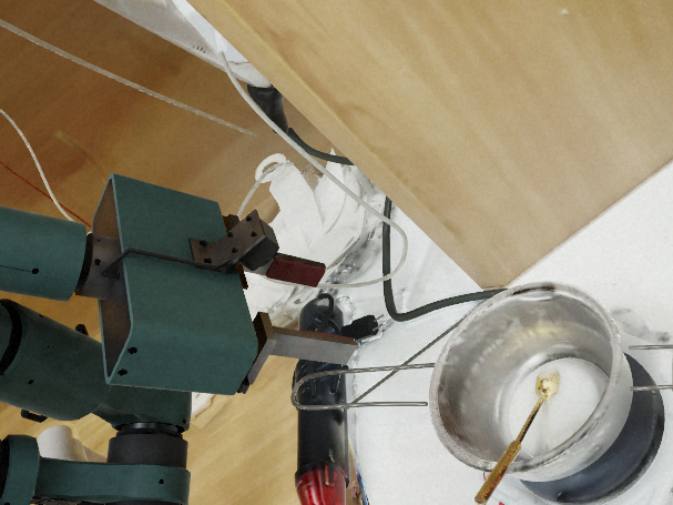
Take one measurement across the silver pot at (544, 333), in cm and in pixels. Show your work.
Actual span ≈ 10.8 cm
Edges: (462, 321), (531, 481)
Apparent span = √((531 - 462)² + (481 - 321)²) = 174 px
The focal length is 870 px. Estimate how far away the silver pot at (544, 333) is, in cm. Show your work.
Depth = focal length × actual span / apparent span = 870 × 10.8 / 174 = 54.0 cm
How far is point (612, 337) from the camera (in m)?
0.481
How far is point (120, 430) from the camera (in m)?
0.682
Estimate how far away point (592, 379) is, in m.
0.534
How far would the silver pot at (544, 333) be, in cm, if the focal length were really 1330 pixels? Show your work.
Depth = focal length × actual span / apparent span = 1330 × 10.8 / 174 = 82.6 cm
